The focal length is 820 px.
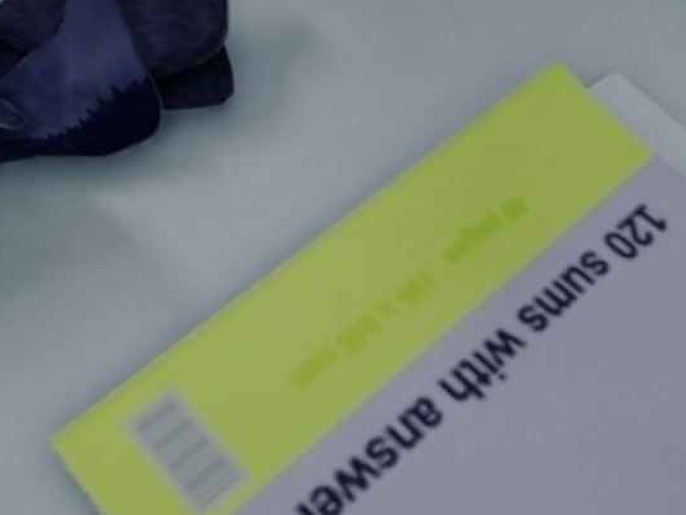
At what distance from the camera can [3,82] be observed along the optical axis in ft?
0.75

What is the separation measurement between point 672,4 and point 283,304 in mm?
234

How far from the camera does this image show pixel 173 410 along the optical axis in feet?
0.63

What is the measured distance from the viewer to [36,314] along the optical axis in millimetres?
216

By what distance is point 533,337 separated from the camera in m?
0.22

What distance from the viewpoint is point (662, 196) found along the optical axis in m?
0.26

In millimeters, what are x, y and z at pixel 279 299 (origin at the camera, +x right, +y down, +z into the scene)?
(-17, 11, 213)

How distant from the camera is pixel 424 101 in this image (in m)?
0.29

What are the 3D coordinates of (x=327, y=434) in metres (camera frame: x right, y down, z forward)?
(-0.004, 0.042, 0.195)

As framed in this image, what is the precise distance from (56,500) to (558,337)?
0.438 feet

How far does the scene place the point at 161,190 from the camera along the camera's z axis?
24.7 cm

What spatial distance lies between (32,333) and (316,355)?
77mm

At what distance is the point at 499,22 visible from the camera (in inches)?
12.73

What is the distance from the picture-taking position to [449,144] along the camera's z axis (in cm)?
24.8

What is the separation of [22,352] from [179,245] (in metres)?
0.06

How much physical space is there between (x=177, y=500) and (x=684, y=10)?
0.29 m

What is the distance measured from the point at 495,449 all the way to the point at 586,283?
2.31 inches

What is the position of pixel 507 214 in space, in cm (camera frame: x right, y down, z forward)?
(4.6, -1.2, 24.1)
